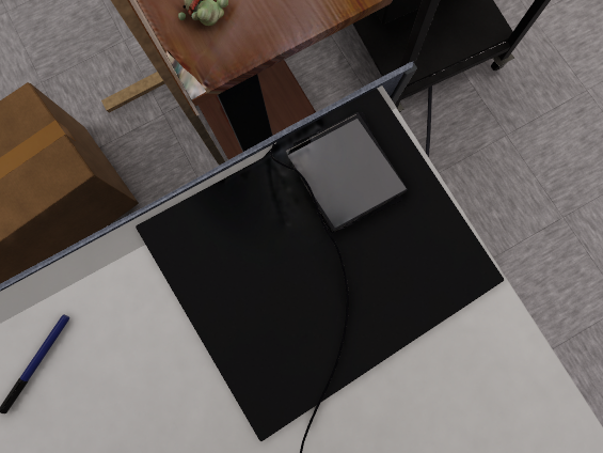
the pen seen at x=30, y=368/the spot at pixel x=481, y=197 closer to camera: the pen seen at x=30, y=368
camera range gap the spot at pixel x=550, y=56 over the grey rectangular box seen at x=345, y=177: 0.82 metres
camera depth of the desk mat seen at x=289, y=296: 0.59 metres
